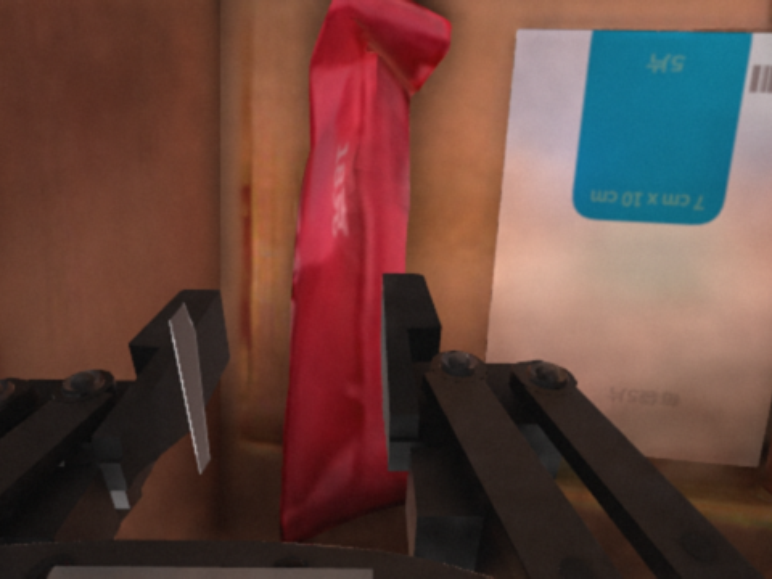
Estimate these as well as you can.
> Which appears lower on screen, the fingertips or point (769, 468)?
point (769, 468)
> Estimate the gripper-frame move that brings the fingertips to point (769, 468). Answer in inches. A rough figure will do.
6 inches right, 3 inches down, 2 inches forward
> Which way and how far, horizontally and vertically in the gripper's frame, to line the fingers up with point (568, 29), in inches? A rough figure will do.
3 inches right, 2 inches up
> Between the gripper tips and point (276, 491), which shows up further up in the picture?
the gripper tips
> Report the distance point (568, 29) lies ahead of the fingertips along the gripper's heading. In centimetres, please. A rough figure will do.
about 10 centimetres
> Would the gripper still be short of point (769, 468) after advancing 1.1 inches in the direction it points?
yes
